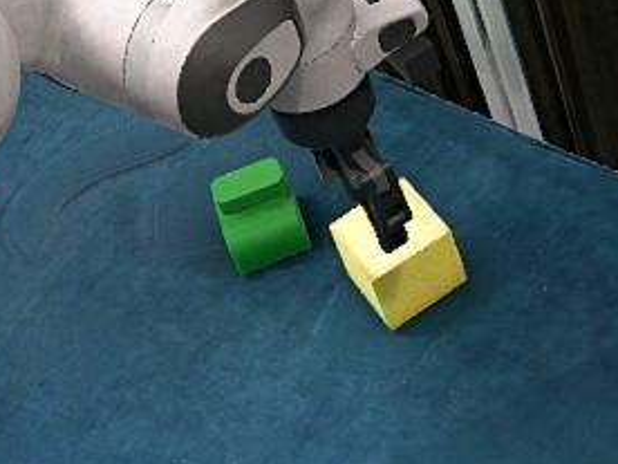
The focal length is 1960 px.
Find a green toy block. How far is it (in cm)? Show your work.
Position in the image: (247, 227)
Edges: (240, 168), (275, 259)
Apparent size = √((275 − 240)² + (259 − 168)²) = 97 px
Real size ≈ 8.1 cm
Depth = focal length × real size / apparent size = 1960 × 8.1 / 97 = 163.7 cm
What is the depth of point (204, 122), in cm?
124.5
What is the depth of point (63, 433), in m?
1.58
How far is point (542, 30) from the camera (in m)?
2.21
